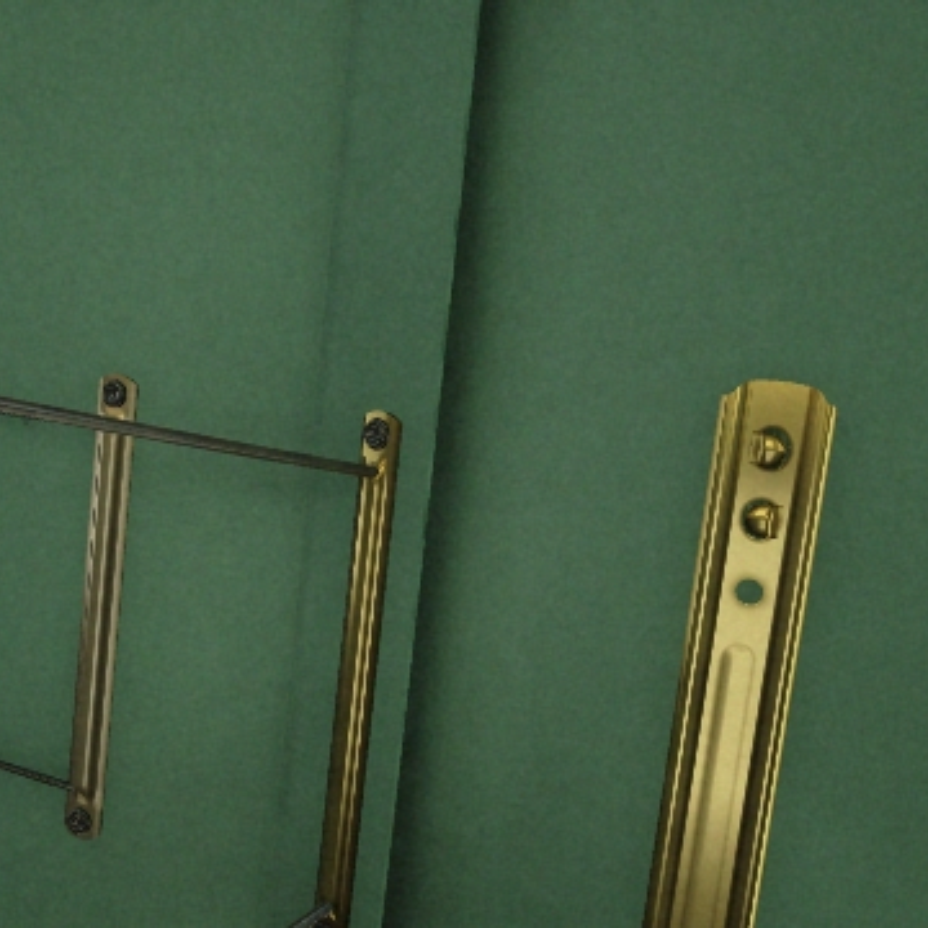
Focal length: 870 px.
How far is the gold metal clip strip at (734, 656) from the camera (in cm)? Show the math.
Physical span ≈ 1.7 cm
Opposite edges: (683, 649), (795, 666)
Span in the image = √((795 - 683)² + (666 - 649)²) = 113 px
Distance from the camera = focal length · physical span / span in the image = 870 · 1.7 / 113 = 13.1 cm
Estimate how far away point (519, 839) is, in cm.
15.6
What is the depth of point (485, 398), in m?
0.154
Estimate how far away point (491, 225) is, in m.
0.152
